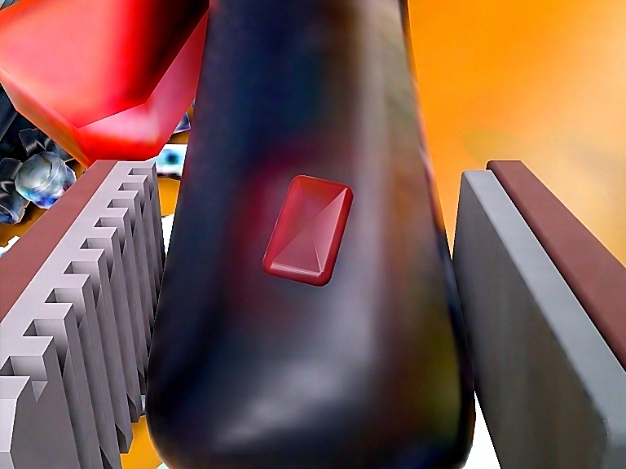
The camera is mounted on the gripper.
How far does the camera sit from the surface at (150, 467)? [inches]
Around 7 in

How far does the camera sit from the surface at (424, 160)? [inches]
Around 3 in

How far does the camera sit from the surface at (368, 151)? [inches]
Around 3 in

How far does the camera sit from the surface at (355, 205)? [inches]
Around 3 in

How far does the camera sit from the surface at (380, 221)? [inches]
Around 3 in

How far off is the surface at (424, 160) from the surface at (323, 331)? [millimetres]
Around 25 mm

